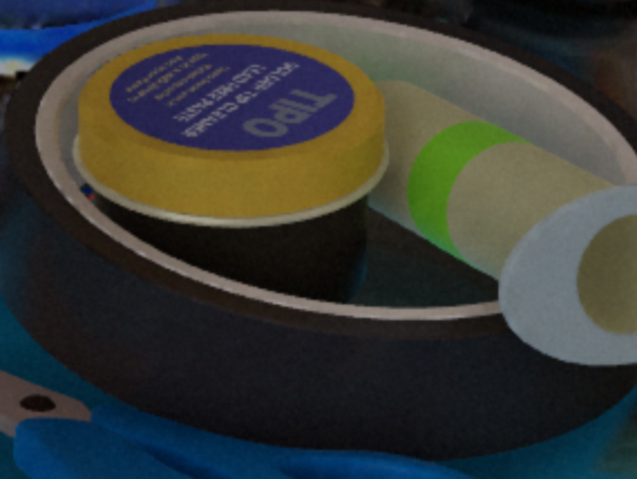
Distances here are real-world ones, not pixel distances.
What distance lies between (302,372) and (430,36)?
0.284ft

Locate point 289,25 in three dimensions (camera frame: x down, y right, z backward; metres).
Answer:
(-0.031, -0.004, -0.681)

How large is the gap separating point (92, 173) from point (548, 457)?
0.071 metres

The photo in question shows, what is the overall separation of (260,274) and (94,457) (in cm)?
4.0

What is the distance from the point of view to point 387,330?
24.01 inches

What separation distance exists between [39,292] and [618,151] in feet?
0.283

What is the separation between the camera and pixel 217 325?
611mm

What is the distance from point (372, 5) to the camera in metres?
0.701

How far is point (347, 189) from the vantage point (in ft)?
2.059

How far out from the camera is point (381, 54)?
0.684 meters

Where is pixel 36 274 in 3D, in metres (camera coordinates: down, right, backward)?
(0.005, -0.037, -0.630)

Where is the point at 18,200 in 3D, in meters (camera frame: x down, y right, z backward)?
(-0.005, -0.040, -0.632)

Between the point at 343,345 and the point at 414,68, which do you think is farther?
the point at 414,68

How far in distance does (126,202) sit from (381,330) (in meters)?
0.040

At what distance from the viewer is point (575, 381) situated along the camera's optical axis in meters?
0.626

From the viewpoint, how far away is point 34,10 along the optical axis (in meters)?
0.680

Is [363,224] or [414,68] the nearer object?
[363,224]

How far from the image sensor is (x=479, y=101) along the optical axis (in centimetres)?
68.2

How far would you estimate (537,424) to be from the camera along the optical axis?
625mm

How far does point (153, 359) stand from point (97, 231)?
1.9cm
